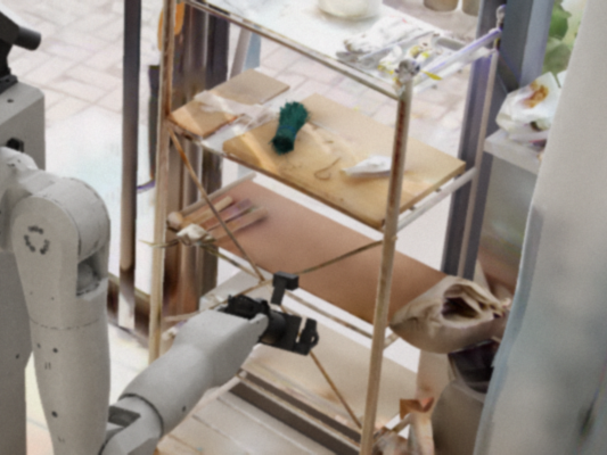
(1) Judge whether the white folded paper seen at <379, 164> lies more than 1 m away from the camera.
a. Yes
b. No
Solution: a. Yes
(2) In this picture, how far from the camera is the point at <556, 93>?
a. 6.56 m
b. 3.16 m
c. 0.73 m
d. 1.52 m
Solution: b. 3.16 m
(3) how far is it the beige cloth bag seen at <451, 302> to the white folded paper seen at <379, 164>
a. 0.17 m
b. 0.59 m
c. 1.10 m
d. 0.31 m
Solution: d. 0.31 m
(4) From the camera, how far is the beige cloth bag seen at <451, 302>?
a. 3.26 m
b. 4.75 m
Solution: a. 3.26 m
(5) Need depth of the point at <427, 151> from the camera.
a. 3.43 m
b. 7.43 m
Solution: a. 3.43 m
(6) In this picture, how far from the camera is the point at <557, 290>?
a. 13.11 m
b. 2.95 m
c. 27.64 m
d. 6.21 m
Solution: b. 2.95 m
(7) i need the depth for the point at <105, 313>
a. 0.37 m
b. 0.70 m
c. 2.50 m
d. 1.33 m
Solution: c. 2.50 m
